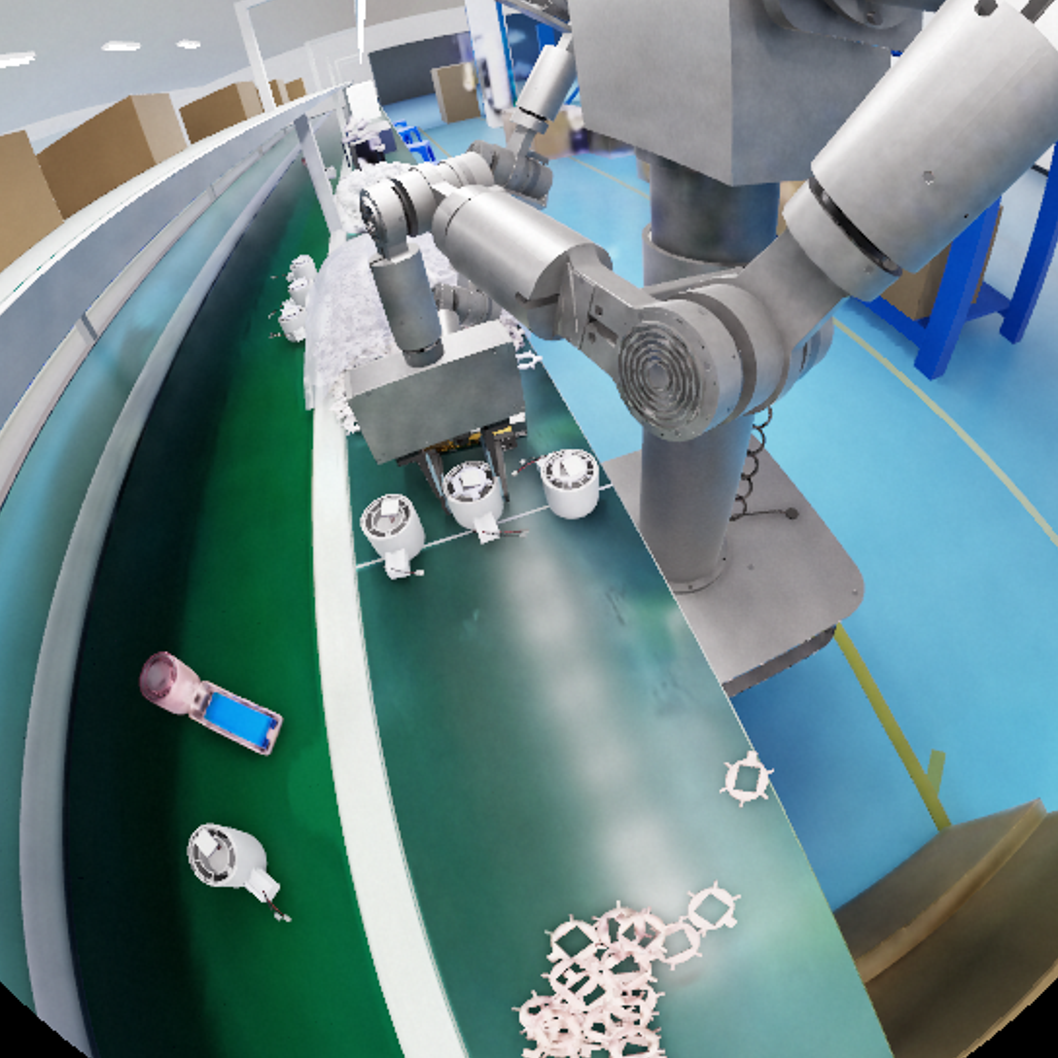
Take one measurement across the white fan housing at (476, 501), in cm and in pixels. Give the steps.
Physical size ≈ 5.5 cm
Edge pixels: (451, 510), (499, 494)
Apparent size = sqrt((499 - 451)^2 + (510 - 494)^2) = 51 px
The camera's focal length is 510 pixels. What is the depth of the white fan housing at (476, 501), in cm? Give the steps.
Depth = focal length * physical size / apparent size = 510 * 5.5 / 51 = 55.0 cm
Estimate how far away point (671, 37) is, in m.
0.283
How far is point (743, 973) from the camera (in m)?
0.228
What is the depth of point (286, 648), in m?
0.505
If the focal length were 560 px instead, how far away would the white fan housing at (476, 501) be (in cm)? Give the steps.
Depth = focal length * physical size / apparent size = 560 * 5.5 / 51 = 60.4 cm
